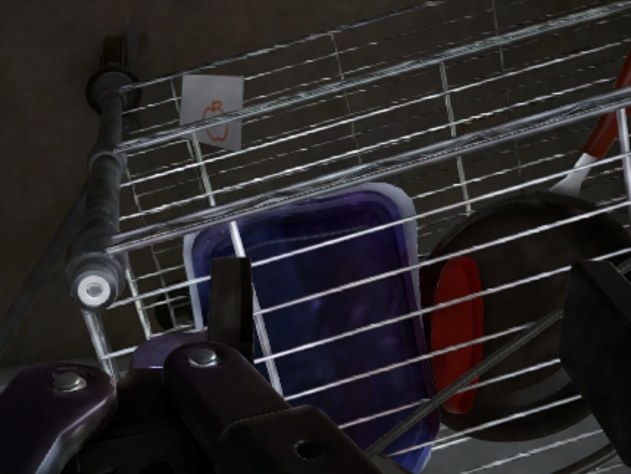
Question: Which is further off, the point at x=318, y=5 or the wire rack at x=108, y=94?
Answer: The point at x=318, y=5.

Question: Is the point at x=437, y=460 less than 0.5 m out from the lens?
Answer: Nope.

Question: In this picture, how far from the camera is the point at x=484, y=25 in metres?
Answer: 1.52 m.

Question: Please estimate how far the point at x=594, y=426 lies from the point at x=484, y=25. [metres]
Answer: 0.69 m.

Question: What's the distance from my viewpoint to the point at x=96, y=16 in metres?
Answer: 1.37 m.

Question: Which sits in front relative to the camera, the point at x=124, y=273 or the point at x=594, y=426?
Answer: The point at x=124, y=273.

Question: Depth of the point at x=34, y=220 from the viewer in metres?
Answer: 1.44 m.

